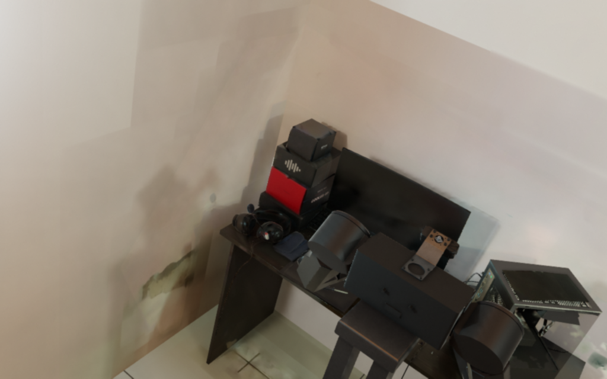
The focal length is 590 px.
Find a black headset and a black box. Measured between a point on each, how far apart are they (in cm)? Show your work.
Black headset: at (244, 222), depth ≈ 227.2 cm
Black box: at (308, 147), depth ≈ 229.9 cm
Offset in the image plane ≈ 38.4 cm
Depth offset = 229.9 − 227.2 = 2.7 cm
Total distance = √(offset in the image plane² + depth offset²) = √(38.4² + 2.7²) = 38.5 cm
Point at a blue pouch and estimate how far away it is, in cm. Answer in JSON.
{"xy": [284, 248], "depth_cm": 228.9}
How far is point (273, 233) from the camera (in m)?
2.262
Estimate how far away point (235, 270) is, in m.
2.434
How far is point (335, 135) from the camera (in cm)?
238.2
